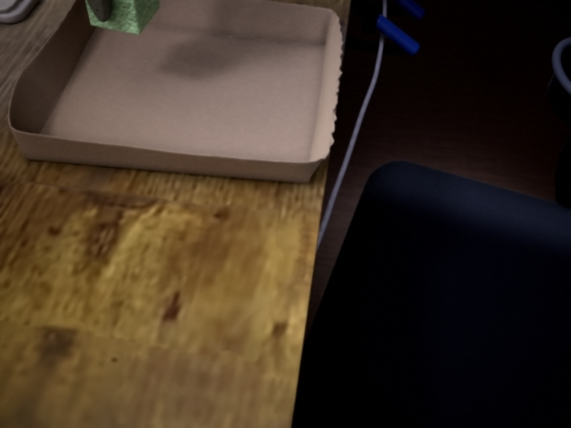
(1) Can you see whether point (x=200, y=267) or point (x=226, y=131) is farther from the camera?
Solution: point (x=226, y=131)
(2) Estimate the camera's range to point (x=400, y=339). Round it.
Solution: 0.48 m
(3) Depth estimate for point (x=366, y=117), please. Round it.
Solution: 1.33 m
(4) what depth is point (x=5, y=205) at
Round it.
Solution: 0.37 m
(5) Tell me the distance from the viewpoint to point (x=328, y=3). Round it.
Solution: 0.52 m
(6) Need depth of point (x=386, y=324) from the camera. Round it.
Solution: 0.49 m
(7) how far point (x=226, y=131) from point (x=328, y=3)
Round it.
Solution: 0.18 m
